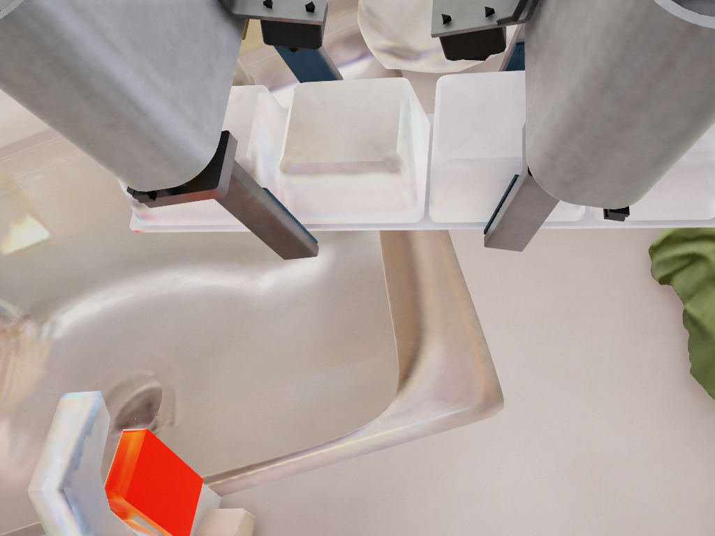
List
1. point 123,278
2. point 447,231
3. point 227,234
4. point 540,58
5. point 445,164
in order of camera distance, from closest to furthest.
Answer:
point 540,58 < point 445,164 < point 447,231 < point 227,234 < point 123,278

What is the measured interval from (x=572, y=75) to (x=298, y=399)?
1.536ft

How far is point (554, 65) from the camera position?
23.2 centimetres

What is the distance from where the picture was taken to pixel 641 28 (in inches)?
7.07

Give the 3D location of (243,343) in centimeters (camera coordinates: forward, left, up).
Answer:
(69.5, 10.7, -7.1)

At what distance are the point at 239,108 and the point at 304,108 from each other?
3.4 centimetres

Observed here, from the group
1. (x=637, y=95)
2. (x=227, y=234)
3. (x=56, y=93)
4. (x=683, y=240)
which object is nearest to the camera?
(x=637, y=95)

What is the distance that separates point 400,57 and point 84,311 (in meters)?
0.443

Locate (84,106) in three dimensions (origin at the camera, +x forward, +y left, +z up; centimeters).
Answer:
(22.9, 8.5, 5.0)

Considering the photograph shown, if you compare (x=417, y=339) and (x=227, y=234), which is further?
(x=227, y=234)

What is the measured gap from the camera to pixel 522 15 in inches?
10.44

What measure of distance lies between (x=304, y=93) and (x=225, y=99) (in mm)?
93

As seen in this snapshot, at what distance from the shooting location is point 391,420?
39.9 centimetres

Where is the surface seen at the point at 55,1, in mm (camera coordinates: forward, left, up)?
(203, 83, 74)

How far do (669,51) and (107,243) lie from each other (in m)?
0.649

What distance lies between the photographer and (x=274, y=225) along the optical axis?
337 millimetres

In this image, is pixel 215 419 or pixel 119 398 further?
pixel 119 398

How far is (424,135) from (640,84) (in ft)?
0.632

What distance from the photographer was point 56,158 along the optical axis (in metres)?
0.672

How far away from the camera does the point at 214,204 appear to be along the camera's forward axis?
0.377 meters

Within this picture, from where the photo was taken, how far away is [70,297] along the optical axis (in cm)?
78.3

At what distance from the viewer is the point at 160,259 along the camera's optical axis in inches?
29.88

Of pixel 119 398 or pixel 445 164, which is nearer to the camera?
pixel 445 164
